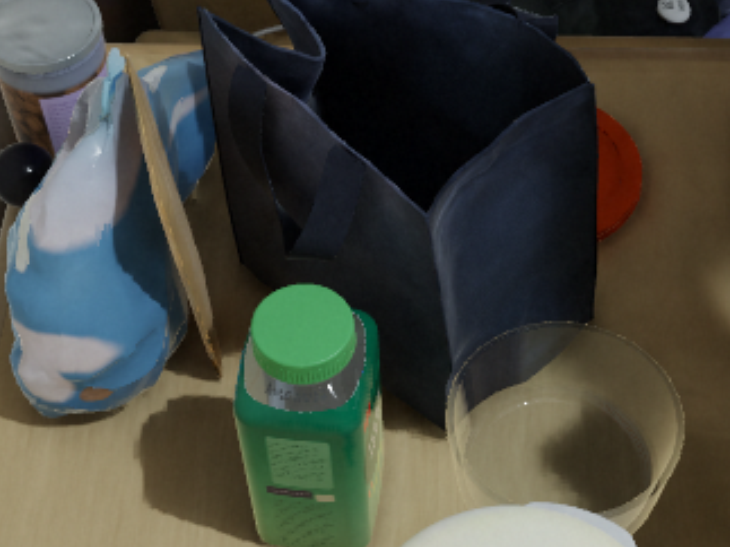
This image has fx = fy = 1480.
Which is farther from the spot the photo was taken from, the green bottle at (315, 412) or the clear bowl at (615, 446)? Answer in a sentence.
The clear bowl lies farther out.
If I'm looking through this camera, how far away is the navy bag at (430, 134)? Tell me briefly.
Maybe 100.8 centimetres.
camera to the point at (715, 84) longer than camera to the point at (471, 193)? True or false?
True
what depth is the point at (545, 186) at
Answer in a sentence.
I'd estimate 91.8 centimetres.
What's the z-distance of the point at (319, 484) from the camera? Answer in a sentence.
I'd say 88.0 centimetres.
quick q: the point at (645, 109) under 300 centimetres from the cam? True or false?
True
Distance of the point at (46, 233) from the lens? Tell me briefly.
Estimated at 92.3 centimetres.
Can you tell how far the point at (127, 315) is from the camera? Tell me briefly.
94.8 centimetres.
